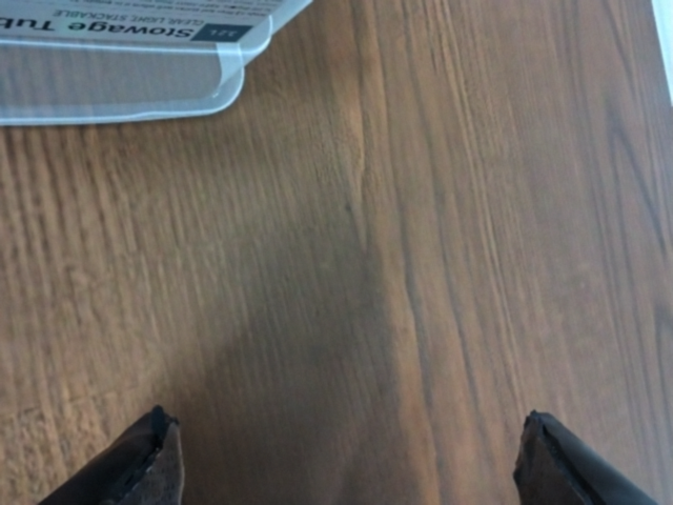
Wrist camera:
Query: Please tell me the depth of pixel (407, 132) as seen from the camera. Report lengths in centimetres. No need to be exact.
Result: The distance from the camera to pixel (407, 132) is 27 centimeters.
Query: Which is nearest the camera out of pixel (481, 114) and pixel (33, 33)?
Result: Looking at pixel (481, 114) and pixel (33, 33), the camera sits closer to pixel (33, 33).
Query: What's the distance to pixel (383, 484) from the camera position? Report lengths in centimetres. No need to be exact.
Result: The distance from the camera to pixel (383, 484) is 23 centimeters.
Query: Pixel (452, 391) and pixel (383, 484): distance? Report lengths in centimetres. No need to be exact.
Result: Pixel (452, 391) and pixel (383, 484) are 5 centimeters apart.
Query: Which sits closer to the camera, pixel (98, 375) or pixel (452, 391), in this frame?
Result: Between pixel (98, 375) and pixel (452, 391), the one that comes first in depth is pixel (98, 375).
Query: What depth would a depth sensor at the camera report for pixel (337, 497)? Report lengths in centimetres. No need to be exact.
Result: The distance between the lens and pixel (337, 497) is 22 centimeters.
